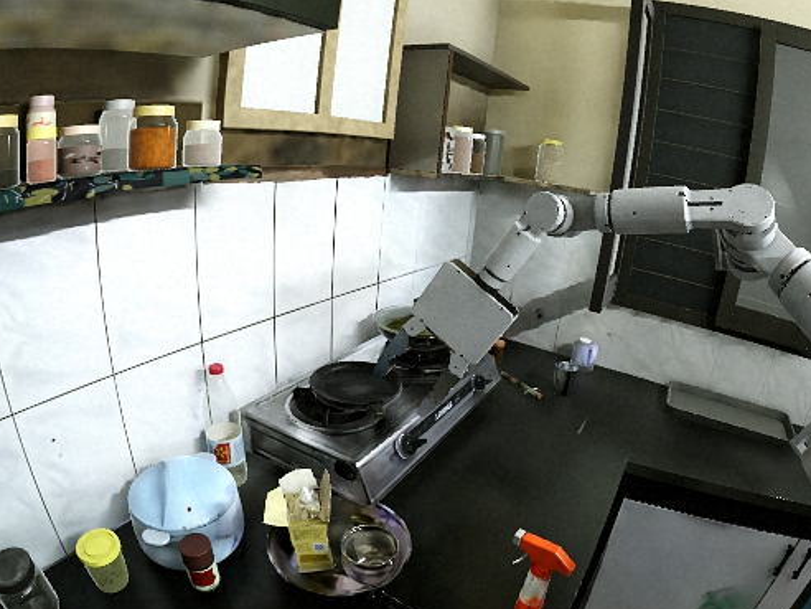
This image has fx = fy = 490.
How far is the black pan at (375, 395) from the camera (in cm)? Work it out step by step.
Actual size ~ 19.1 cm
Opposite edges: (311, 374), (396, 396)
Apparent size = sqrt((396 - 311)**2 + (396 - 374)**2) = 88 px
Depth = focal length * actual size / apparent size = 490 * 19.1 / 88 = 106.4 cm
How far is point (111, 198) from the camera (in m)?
0.609
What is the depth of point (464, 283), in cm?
82.0
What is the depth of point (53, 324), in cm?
56.9
